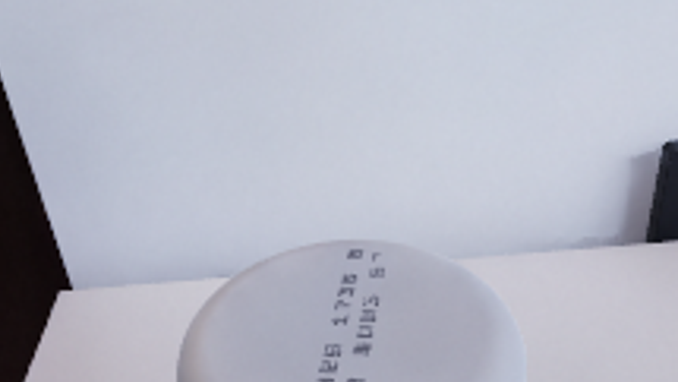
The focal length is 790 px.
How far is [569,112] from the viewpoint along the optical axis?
372 millimetres

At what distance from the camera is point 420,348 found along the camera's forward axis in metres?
0.084

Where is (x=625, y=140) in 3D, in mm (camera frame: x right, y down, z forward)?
(131, -23, 381)

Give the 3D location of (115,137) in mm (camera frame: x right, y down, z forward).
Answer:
(-106, -25, 367)

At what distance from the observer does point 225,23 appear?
1.120 feet

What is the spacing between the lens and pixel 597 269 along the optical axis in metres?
0.383

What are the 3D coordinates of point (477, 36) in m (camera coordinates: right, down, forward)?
(0.058, -0.066, 0.351)

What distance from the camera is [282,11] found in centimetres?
34.0

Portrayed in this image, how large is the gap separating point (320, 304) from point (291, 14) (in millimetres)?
265

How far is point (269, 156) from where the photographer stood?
1.234 ft

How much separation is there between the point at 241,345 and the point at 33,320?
1.024 metres

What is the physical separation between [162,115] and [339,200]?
0.312 ft

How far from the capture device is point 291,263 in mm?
98

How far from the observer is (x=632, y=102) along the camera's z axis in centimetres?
37.1

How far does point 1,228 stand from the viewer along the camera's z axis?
0.938 meters
